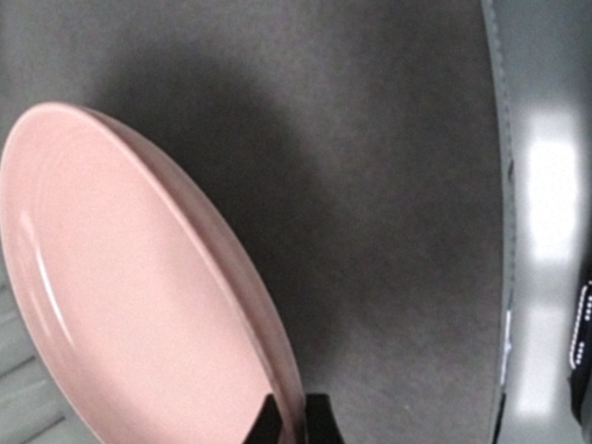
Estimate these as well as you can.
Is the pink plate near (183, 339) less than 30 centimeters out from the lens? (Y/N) Y.
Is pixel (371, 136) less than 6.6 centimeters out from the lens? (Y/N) N.
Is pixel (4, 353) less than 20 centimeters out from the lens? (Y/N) N.
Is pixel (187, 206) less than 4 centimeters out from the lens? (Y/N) N.
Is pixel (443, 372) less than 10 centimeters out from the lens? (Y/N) N.
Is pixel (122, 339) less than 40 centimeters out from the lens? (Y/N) Y.
